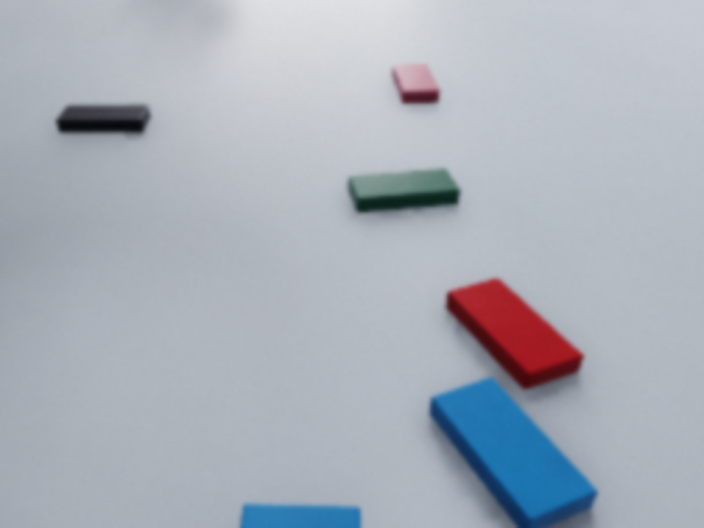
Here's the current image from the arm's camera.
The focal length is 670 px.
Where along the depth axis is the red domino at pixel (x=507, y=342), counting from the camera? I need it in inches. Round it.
8 inches
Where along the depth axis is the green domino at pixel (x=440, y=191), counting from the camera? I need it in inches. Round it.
11 inches
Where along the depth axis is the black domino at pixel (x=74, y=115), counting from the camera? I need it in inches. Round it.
14 inches
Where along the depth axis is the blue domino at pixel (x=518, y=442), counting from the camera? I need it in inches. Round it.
7 inches
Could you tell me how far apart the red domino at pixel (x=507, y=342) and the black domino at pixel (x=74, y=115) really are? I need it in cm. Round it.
25 centimetres
